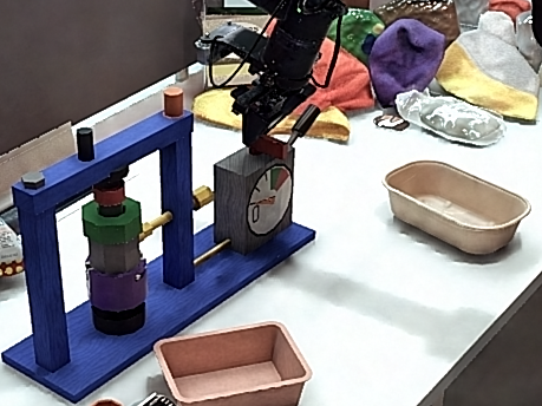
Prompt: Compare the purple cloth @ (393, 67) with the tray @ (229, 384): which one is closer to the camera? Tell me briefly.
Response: It looks like the tray is nearer.

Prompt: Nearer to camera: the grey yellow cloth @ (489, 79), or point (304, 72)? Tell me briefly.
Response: Looks like point (304, 72).

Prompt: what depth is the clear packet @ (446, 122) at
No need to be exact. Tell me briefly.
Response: Roughly 1.6 meters from the viewpoint.

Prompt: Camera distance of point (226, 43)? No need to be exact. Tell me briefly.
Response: Close to 1.2 meters.

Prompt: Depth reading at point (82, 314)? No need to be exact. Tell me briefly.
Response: About 1.2 meters from the camera.

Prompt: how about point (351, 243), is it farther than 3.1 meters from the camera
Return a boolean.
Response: False

